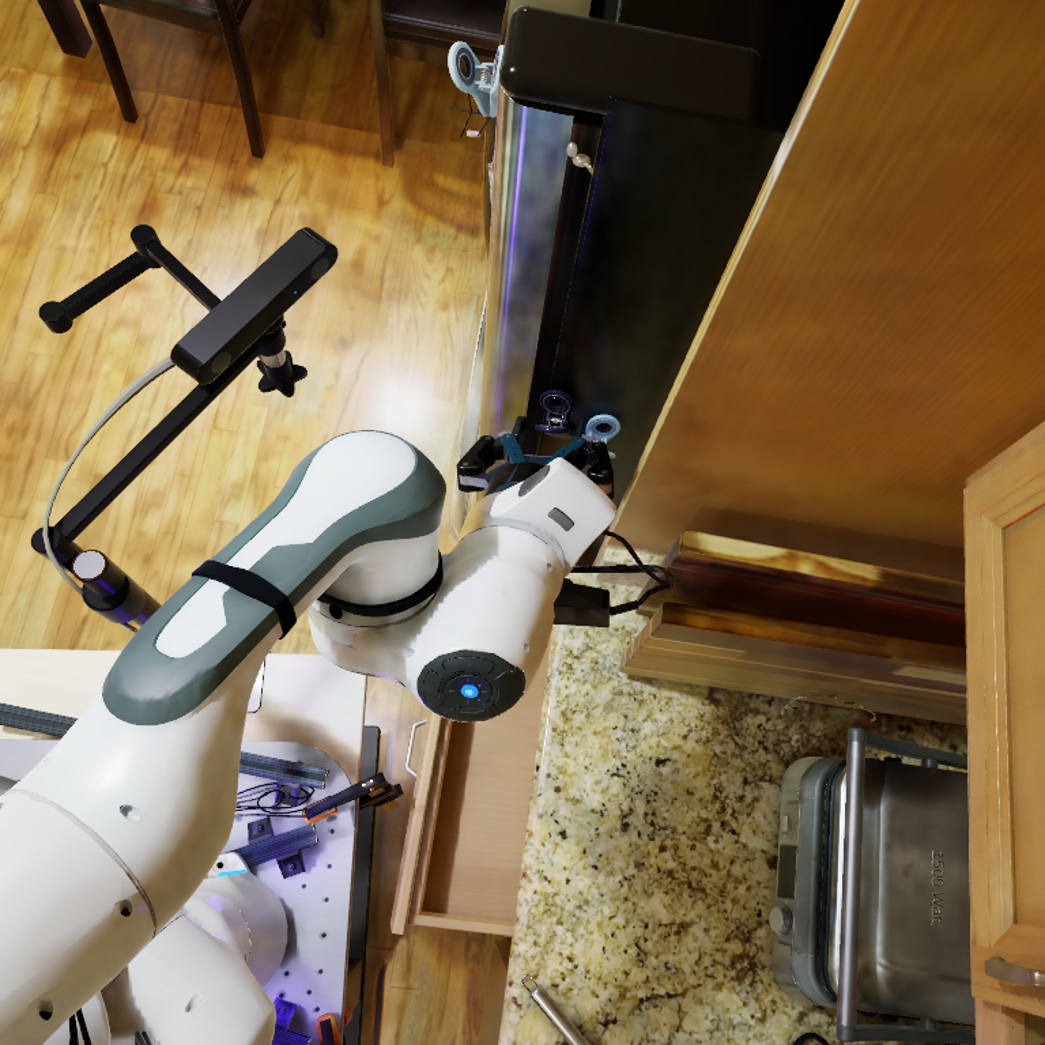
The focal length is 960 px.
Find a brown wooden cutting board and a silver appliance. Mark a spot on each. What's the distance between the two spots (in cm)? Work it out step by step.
Brown wooden cutting board: pixel (780, 666), depth ≈ 112.8 cm
Silver appliance: pixel (882, 838), depth ≈ 113.8 cm
Difference across the image ≈ 23.9 cm
Depth difference = 113.8 - 112.8 = 1.0 cm
Total distance = sqrt(difference across the image^2 + depth difference^2) = sqrt(23.9^2 + 1.0^2) = 23.9 cm
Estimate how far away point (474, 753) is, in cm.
141.8
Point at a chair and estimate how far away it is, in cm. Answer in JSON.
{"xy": [204, 15], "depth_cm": 217.5}
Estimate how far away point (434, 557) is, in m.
0.67
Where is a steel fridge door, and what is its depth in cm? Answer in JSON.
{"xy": [523, 153], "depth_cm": 61.6}
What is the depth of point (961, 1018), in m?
1.10
